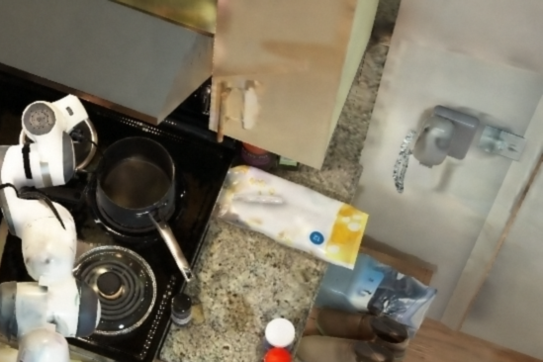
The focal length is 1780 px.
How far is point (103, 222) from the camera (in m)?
4.051
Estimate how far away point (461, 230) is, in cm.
436.0
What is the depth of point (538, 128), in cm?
374.0
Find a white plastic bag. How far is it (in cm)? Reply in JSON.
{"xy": [316, 217], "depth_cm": 406.9}
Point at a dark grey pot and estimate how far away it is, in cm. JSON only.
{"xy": [124, 197], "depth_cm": 405.3}
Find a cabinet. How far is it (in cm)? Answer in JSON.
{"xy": [262, 107], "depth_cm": 337.2}
